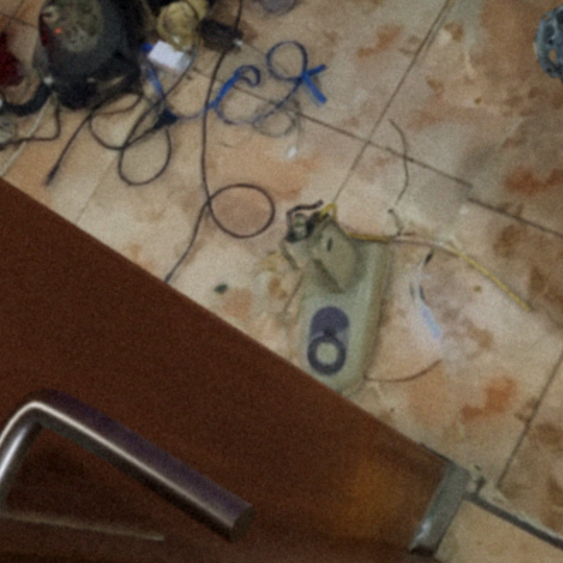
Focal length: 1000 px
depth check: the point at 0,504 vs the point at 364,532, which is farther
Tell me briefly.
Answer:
I think the point at 364,532.
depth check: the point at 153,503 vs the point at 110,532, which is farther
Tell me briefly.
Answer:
I think the point at 153,503.
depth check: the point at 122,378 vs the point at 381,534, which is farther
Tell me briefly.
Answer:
I think the point at 381,534.
